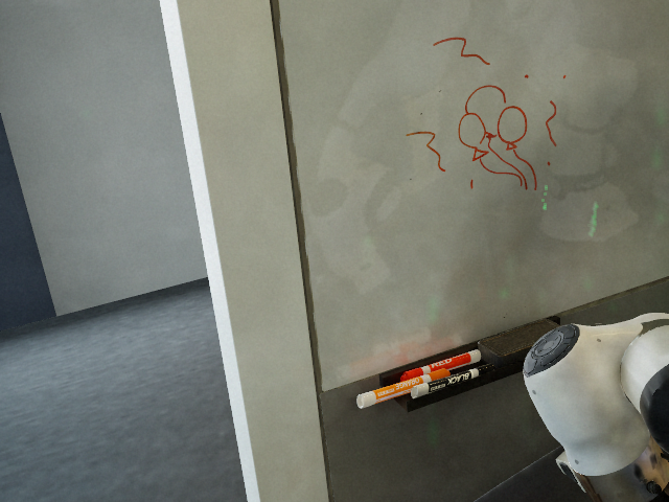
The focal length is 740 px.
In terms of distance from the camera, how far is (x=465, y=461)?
1.165 metres

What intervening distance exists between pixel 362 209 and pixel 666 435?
1.436 ft

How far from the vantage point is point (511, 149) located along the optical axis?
994mm

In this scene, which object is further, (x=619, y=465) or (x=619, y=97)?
(x=619, y=97)

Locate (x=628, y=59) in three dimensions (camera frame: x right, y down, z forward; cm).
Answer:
(40.6, -26.5, 102.4)

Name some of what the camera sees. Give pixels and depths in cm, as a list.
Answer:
- orange marker (384, 395): 98.9 cm
- black marker (469, 374): 100.7 cm

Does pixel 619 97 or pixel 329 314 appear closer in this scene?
pixel 329 314

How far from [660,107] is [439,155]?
37.2cm

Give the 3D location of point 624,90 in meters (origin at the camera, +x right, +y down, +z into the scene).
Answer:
(0.407, -0.225, 1.040)

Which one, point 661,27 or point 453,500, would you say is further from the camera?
point 453,500

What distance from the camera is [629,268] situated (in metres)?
1.169

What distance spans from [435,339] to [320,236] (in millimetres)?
253

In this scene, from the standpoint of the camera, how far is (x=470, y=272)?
1039mm

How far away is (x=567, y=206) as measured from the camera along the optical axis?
107.0 cm

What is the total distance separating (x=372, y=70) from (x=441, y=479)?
0.647 metres

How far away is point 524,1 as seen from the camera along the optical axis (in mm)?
925

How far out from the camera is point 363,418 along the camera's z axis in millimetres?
1051

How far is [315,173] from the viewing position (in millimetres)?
887
